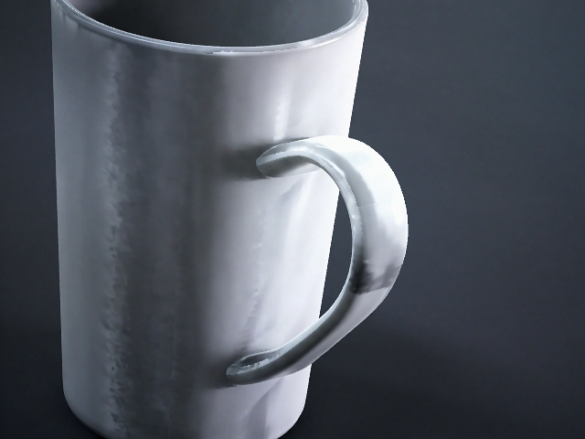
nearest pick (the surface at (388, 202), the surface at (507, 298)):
the surface at (388, 202)
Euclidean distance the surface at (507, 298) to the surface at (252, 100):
18.5 cm
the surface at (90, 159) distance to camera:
56.3 cm
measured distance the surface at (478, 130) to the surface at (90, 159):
29.2 cm
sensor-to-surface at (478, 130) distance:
82.7 cm
